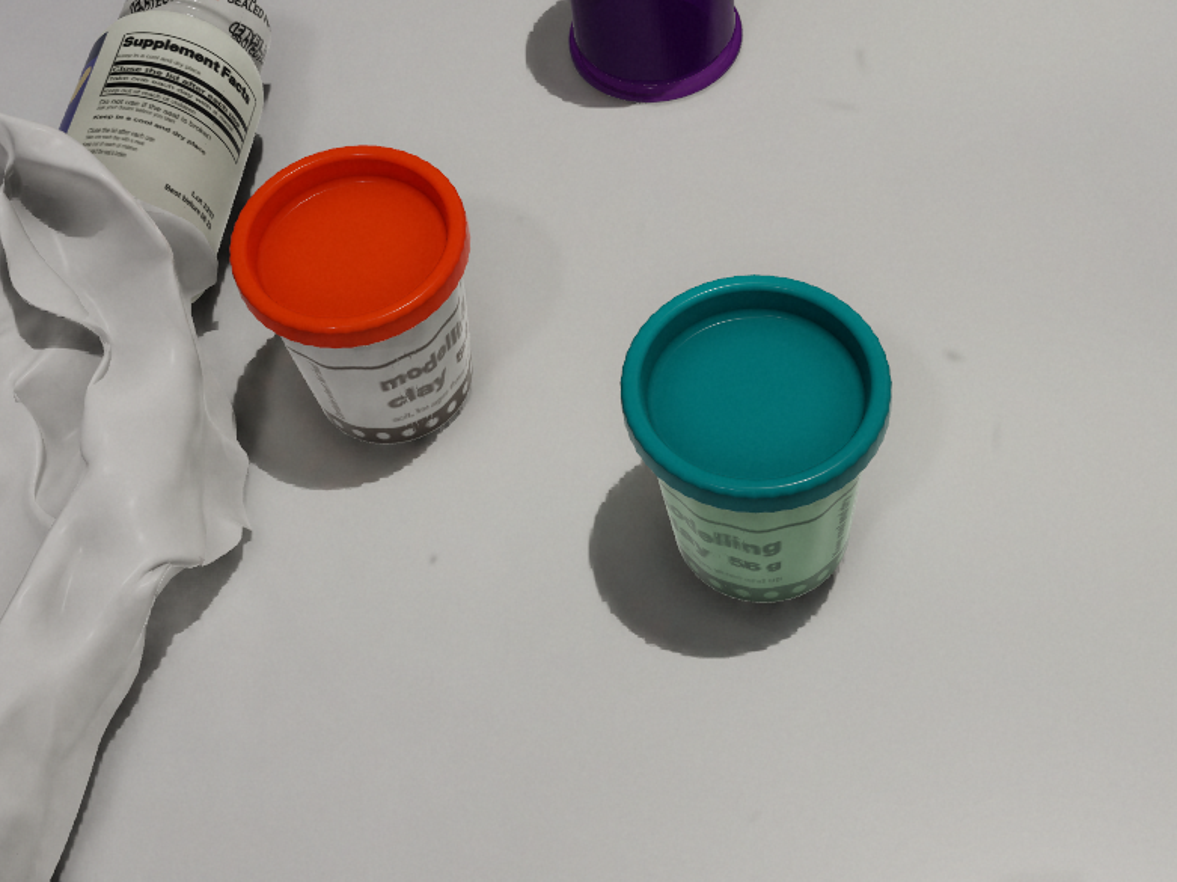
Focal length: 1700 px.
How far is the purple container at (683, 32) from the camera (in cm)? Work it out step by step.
Actual size ≈ 4.1 cm
Edge pixels: (571, 12), (733, 0)
Apparent size = √((733 − 571)² + (12 − 0)²) = 162 px
Distance from the camera = focal length × actual size ÷ apparent size = 1700 × 4.1 ÷ 162 = 43.0 cm
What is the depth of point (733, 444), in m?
0.321
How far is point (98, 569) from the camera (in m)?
0.349
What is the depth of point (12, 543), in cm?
37.1
